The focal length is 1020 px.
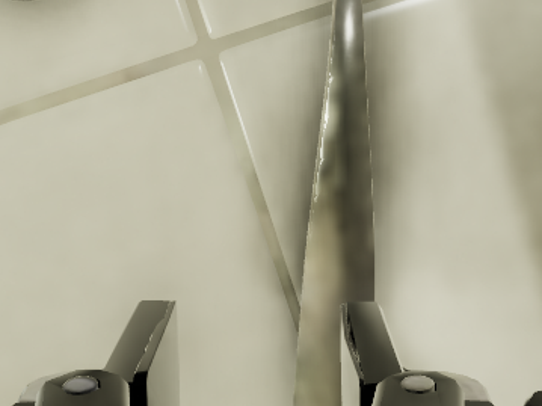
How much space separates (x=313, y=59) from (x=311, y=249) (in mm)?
41

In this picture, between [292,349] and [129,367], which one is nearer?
[129,367]

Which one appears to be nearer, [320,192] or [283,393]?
[320,192]

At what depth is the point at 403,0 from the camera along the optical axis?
216mm

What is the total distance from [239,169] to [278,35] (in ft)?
0.098

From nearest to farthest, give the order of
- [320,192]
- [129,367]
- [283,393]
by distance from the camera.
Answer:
[129,367]
[320,192]
[283,393]

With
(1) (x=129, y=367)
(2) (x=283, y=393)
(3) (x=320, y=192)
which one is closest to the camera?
(1) (x=129, y=367)

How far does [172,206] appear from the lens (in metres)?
0.221

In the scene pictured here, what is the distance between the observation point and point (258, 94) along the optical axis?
0.218 meters

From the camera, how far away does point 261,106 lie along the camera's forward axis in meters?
0.219

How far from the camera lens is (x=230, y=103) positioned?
219mm

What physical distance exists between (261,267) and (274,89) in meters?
0.039

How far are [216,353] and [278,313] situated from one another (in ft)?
0.055

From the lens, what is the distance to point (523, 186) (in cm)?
22.5

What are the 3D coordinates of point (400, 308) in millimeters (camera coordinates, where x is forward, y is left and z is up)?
(228, -29, -24)

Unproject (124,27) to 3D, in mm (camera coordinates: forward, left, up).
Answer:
(214, 30, 36)

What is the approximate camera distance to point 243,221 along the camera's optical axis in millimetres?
223

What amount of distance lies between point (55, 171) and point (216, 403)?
6.3 centimetres

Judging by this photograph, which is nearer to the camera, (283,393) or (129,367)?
(129,367)

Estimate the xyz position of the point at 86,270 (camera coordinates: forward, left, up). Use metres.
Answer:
(0.223, 0.040, -0.015)

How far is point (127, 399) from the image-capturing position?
13.2 centimetres

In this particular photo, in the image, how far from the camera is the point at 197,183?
22.1 cm
